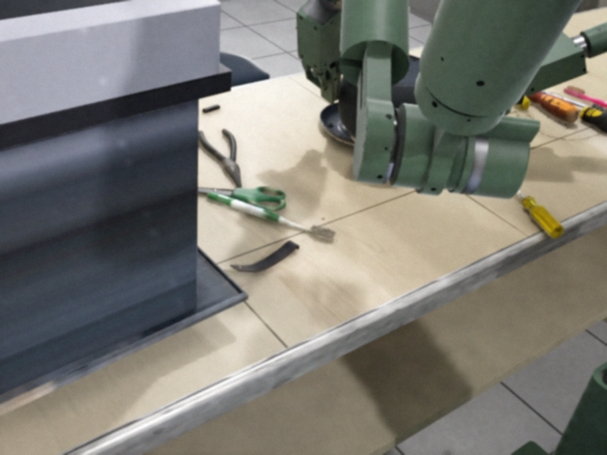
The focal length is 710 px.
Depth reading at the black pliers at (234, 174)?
Approx. 102.5 cm
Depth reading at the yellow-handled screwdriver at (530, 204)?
Approx. 102.2 cm
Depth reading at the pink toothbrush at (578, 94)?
Approx. 137.3 cm
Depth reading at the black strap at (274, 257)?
Approx. 88.9 cm
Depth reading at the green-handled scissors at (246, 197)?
Approx. 97.8 cm
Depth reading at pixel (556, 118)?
Approx. 129.7 cm
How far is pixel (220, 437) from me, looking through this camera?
Approx. 123.2 cm
